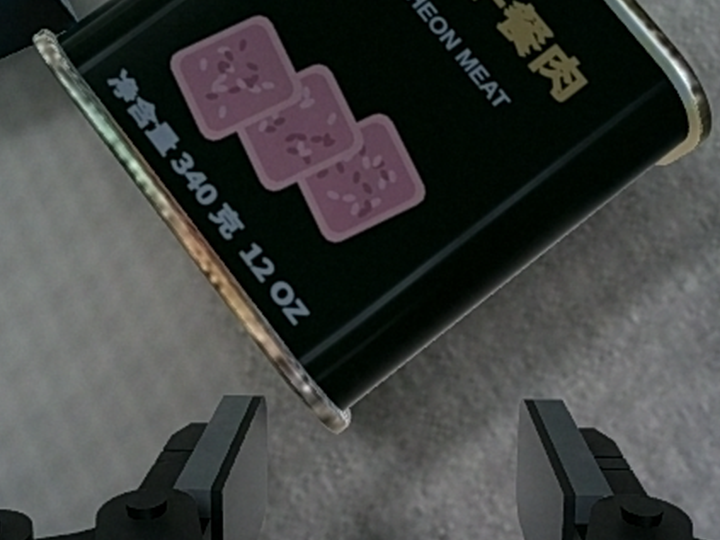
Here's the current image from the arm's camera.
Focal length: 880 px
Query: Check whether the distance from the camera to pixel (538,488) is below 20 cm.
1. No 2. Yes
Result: 2.
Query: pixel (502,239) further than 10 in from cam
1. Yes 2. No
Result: 2.
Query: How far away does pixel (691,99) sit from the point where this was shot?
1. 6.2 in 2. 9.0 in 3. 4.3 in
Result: 1.
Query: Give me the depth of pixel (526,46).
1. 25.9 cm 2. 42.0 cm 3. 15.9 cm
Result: 3.
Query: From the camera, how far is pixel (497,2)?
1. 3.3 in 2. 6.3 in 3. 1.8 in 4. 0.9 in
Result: 2.
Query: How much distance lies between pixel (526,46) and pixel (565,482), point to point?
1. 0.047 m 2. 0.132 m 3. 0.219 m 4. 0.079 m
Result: 4.
